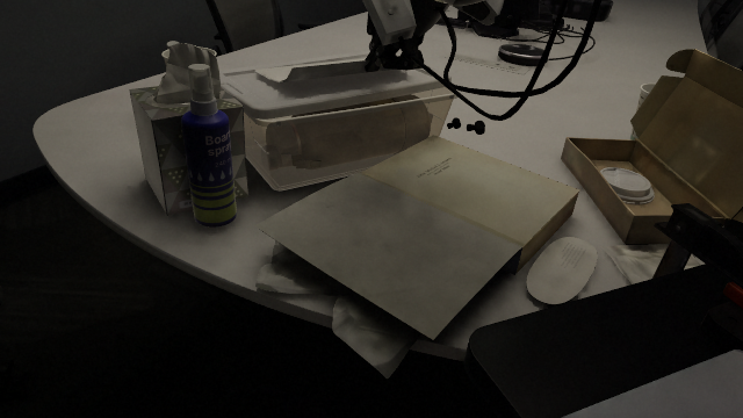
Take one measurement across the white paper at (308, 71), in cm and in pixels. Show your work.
Physical size ≈ 14.7 cm
Edge pixels: (263, 76), (364, 66)
Size in pixels = √((364 - 263)² + (76 - 66)²) = 101 px
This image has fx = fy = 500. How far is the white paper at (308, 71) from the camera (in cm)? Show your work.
Depth = focal length × physical size / size in pixels = 500 × 14.7 / 101 = 72.8 cm
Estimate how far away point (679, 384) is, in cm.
26.8
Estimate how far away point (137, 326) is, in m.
1.43
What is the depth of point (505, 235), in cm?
58.0
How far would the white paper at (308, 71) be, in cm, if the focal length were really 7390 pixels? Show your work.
Depth = focal length × physical size / size in pixels = 7390 × 14.7 / 101 = 1075.6 cm
